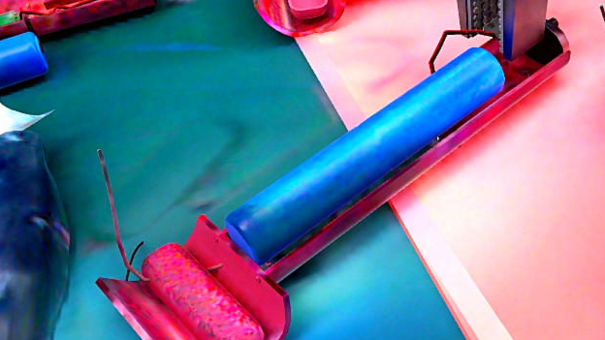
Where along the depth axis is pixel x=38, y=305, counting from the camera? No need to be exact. 14 inches
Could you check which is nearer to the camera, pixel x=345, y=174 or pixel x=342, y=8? Pixel x=345, y=174
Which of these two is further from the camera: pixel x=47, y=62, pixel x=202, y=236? Pixel x=47, y=62
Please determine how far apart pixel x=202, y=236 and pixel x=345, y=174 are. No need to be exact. 3 inches
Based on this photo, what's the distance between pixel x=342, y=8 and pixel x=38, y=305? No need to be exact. 9 inches
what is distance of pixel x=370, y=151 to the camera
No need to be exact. 14 inches
